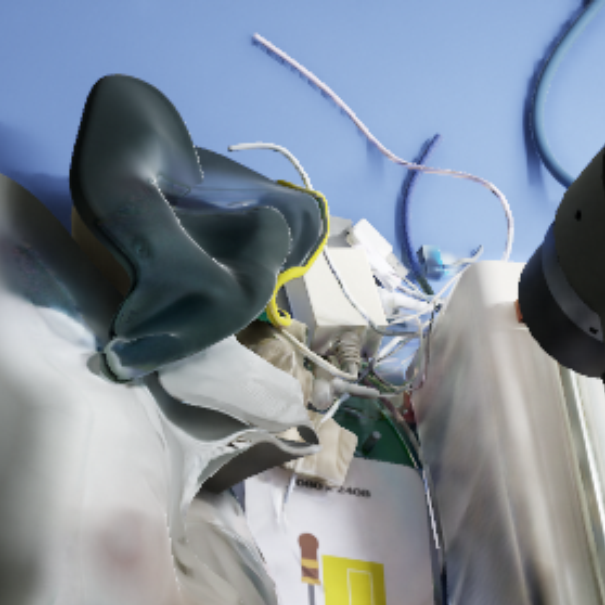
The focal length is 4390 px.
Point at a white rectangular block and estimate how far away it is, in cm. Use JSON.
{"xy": [354, 241], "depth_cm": 207.2}
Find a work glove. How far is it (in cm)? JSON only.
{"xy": [246, 185], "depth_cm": 201.5}
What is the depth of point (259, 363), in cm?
192.7
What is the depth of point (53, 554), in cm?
179.5
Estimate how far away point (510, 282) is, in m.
1.995
